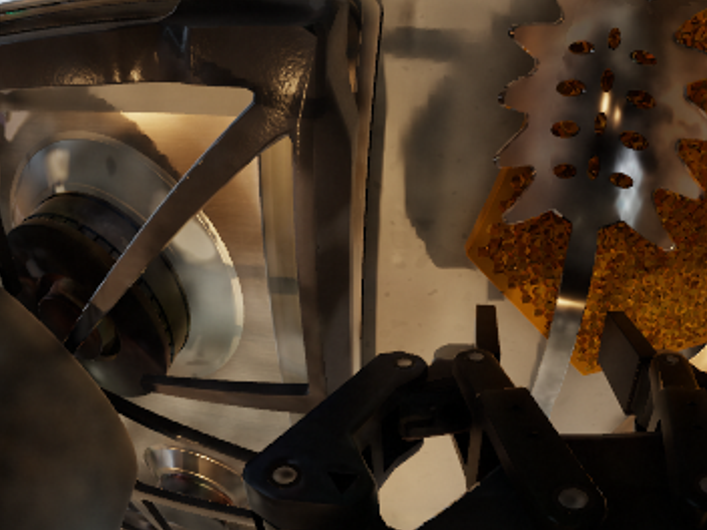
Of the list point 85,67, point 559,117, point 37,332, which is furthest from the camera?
point 37,332

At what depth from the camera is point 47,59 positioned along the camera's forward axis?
0.101m

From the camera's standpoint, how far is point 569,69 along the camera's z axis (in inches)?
4.58

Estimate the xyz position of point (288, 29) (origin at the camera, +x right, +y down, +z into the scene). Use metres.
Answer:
(-0.017, -0.052, 0.092)

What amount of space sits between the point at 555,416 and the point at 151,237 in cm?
21.9

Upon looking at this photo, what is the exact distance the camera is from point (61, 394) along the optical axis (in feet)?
0.473

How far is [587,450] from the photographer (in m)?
0.078

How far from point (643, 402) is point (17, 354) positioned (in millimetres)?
208

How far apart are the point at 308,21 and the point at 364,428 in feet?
0.302

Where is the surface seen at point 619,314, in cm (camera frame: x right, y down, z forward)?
(9.3, 2.0, 13.9)

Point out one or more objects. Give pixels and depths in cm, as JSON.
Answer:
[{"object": "pasta server", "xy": [609, 11], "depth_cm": 9.7}]

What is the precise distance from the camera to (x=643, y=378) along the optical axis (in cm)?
10.7

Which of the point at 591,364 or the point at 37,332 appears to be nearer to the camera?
the point at 37,332

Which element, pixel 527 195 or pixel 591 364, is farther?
pixel 591 364

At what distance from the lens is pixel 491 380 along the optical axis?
0.101m

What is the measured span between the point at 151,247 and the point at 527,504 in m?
0.121

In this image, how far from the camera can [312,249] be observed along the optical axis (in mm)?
125

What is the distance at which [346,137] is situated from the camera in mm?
115
